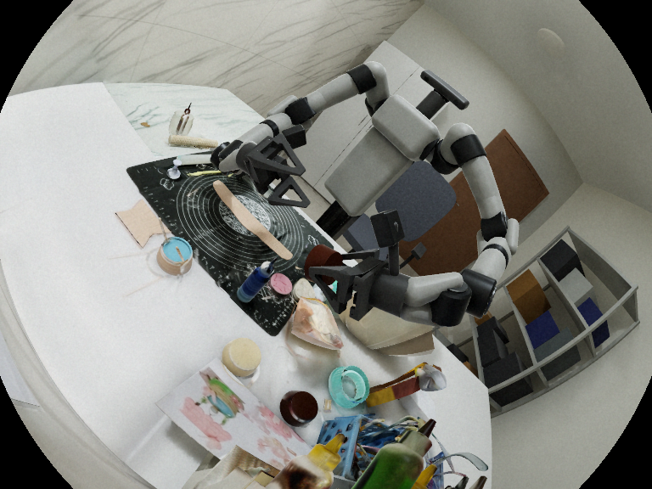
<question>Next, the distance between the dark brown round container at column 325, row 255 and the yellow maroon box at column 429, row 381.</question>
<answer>11.7 in</answer>
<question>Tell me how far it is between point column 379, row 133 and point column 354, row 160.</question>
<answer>4.8 in</answer>
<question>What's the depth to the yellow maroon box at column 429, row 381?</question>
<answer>14.2 in</answer>
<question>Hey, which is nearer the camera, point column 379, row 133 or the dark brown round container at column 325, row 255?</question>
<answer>The dark brown round container at column 325, row 255</answer>
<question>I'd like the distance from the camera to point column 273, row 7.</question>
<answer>32.7 in</answer>
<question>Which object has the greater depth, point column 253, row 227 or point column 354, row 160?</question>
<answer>Point column 354, row 160</answer>
